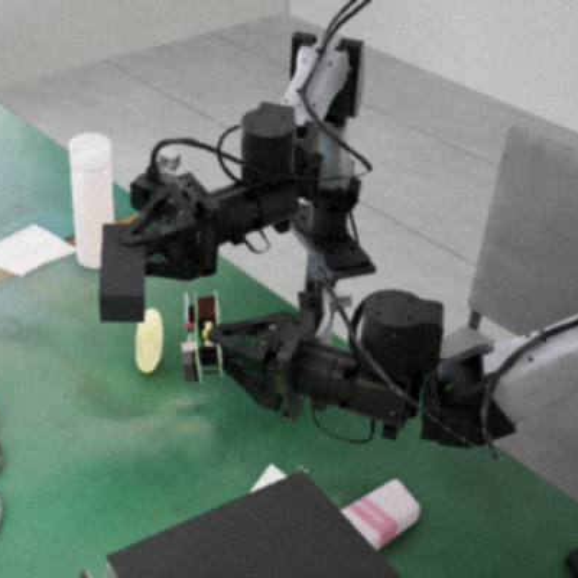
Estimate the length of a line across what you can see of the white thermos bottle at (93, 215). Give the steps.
True span ≈ 6.2 cm
Edge pixels: (73, 217), (113, 214)
Span in pixels = √((113 - 73)² + (217 - 214)²) = 40 px
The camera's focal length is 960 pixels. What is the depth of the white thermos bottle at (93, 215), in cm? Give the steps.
Depth = focal length × true span / span in pixels = 960 × 6.2 / 40 = 148.8 cm
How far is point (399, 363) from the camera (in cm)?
85.4
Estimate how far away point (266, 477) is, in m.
1.114
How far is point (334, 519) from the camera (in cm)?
66.3
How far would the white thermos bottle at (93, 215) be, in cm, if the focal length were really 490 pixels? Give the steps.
Depth = focal length × true span / span in pixels = 490 × 6.2 / 40 = 76.0 cm
